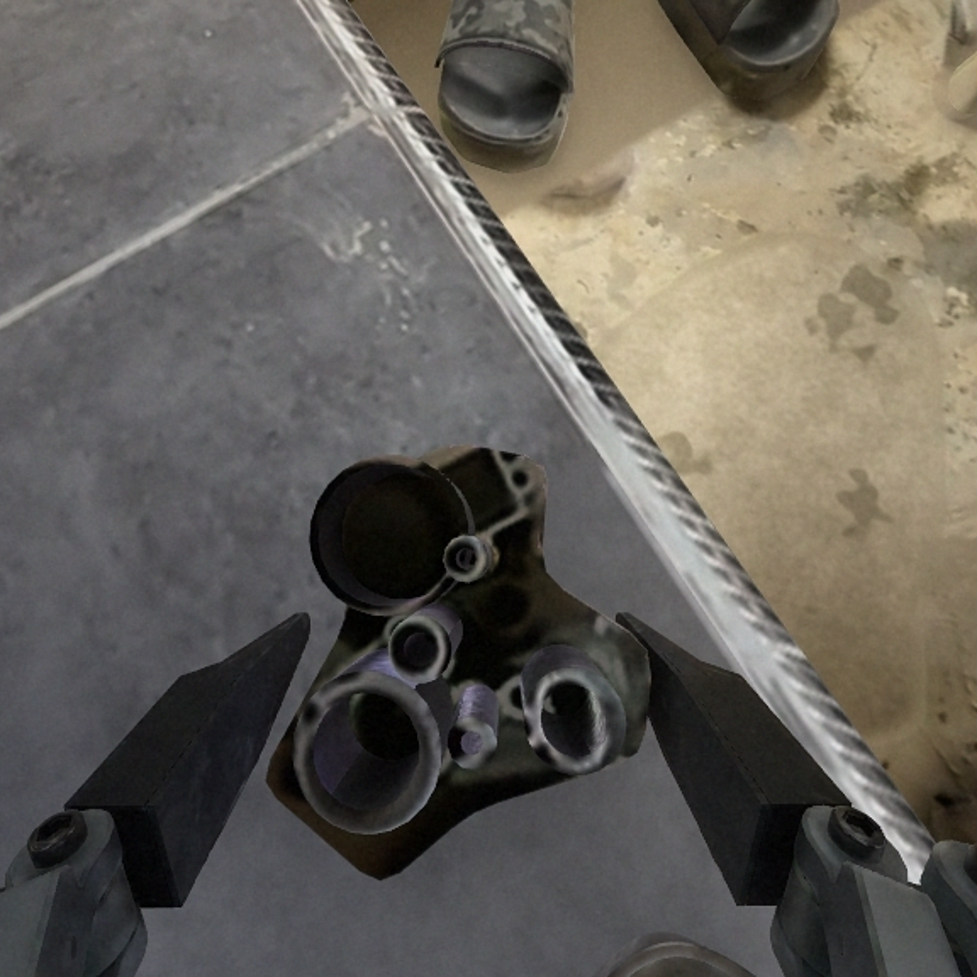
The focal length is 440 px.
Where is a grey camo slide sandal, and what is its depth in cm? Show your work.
Location: (509, 41)
Edges: (439, 86), (574, 86)
Span in the image = 574 − 439 = 135 px
Actual span ≈ 11.2 cm
Distance = focal length × actual span / span in the image = 440 × 11.2 / 135 = 36.5 cm
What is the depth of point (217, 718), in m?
0.076
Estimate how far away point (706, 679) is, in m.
0.085
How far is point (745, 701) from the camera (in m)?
0.079
